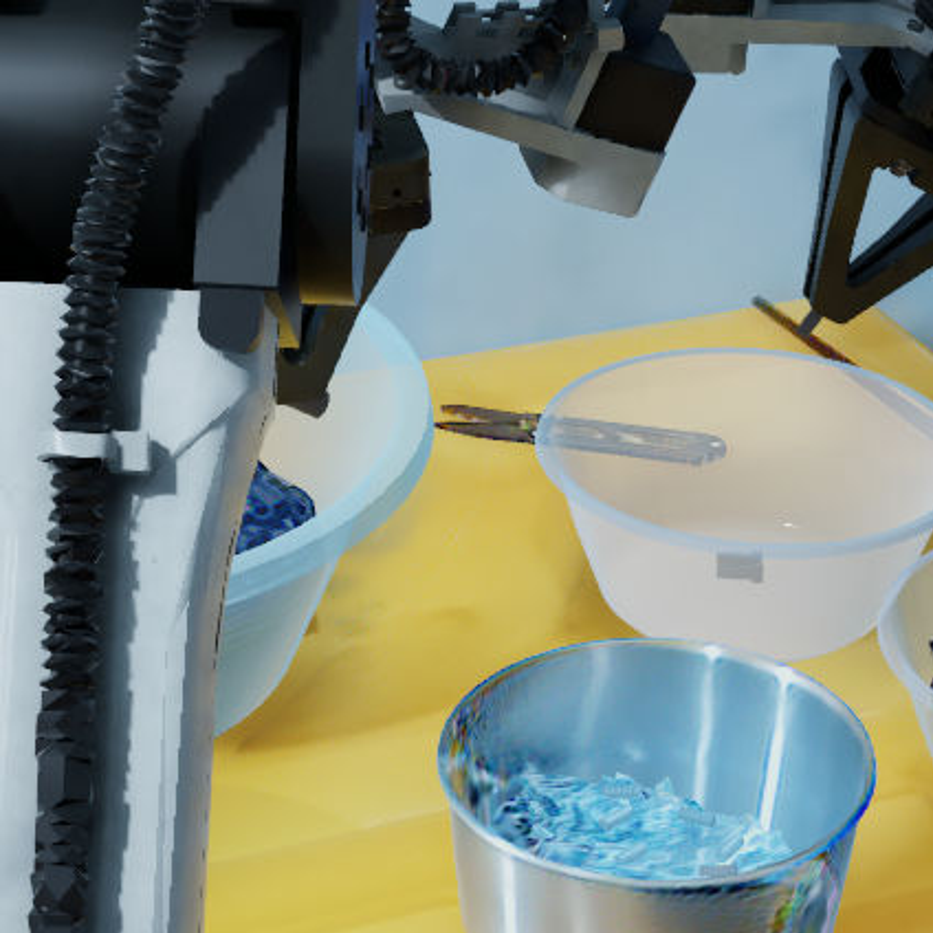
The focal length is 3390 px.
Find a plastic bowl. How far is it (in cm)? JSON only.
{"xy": [654, 478], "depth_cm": 120.3}
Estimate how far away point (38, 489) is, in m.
0.597
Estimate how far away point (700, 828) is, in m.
1.030
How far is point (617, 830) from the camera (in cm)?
102.0
